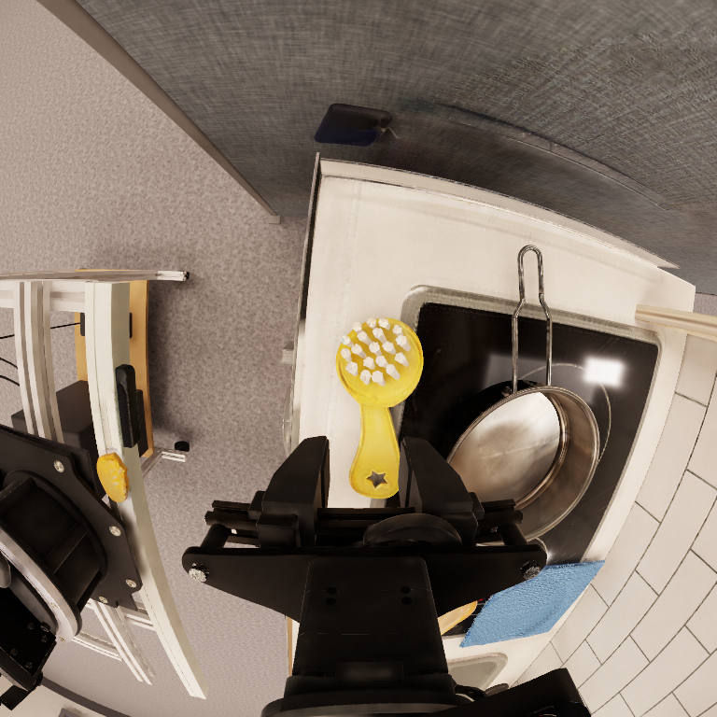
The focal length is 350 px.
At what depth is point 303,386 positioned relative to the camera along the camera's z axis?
0.575ft

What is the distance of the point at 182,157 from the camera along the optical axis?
688mm

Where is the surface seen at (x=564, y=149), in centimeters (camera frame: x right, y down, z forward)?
(16.0, -16.2, 20.8)

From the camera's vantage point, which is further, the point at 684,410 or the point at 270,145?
the point at 270,145

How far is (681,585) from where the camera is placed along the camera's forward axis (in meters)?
0.142

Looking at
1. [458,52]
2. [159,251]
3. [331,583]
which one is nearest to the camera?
[331,583]

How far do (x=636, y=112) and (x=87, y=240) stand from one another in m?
1.069

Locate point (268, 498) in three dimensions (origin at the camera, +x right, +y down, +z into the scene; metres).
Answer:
(-0.026, 0.040, 0.094)

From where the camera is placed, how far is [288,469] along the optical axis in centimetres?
11.0

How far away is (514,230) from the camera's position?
16.4 cm

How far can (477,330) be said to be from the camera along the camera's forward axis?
0.560 feet

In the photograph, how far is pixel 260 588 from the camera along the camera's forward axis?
0.260ft

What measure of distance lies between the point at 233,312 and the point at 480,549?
0.794 meters

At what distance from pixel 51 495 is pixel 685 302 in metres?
0.469

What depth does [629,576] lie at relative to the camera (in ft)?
0.648

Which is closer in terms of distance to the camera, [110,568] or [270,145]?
[110,568]

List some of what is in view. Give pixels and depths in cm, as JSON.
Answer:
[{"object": "silver pot", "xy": [535, 434], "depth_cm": 18.6}, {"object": "blue cloth", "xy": [527, 616], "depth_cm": 23.1}, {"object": "yellow brush", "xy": [375, 376], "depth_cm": 14.8}]

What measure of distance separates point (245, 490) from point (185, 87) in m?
0.928
